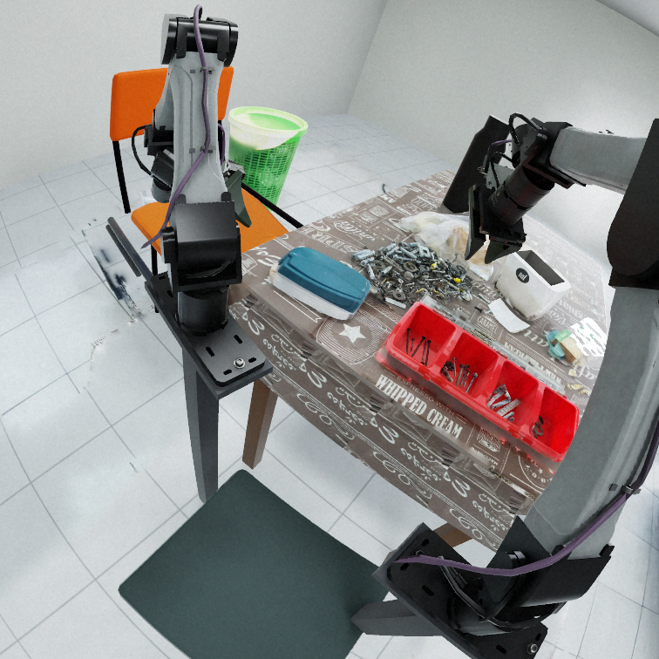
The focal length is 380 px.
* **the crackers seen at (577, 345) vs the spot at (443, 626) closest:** the spot at (443, 626)
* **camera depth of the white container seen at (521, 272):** 67.2 centimetres
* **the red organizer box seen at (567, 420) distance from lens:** 48.7 centimetres
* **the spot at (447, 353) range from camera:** 49.3 centimetres
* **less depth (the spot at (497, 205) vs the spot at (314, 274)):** the spot at (497, 205)
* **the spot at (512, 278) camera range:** 69.5 centimetres
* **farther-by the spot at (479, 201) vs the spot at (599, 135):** 26.1 centimetres
